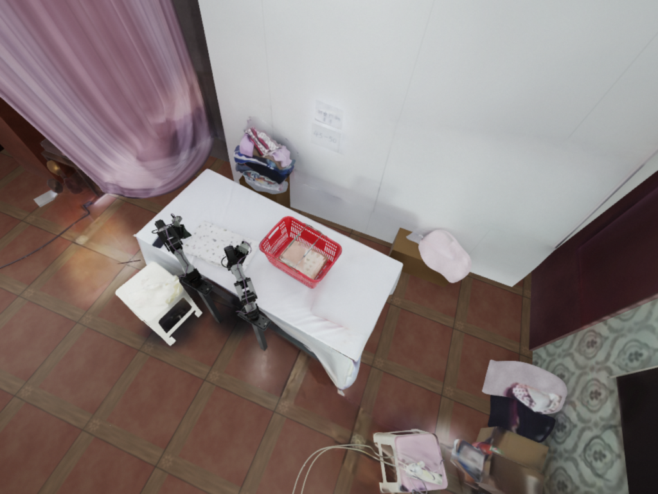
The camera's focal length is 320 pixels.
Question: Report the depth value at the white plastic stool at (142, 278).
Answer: 2.39 metres

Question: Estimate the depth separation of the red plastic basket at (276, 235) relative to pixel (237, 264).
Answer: 0.39 metres

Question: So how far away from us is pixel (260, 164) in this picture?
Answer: 2.66 metres

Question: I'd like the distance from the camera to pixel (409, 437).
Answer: 2.03 metres

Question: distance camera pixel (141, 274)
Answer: 2.41 metres

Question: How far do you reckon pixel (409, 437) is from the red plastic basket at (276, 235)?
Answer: 1.56 metres

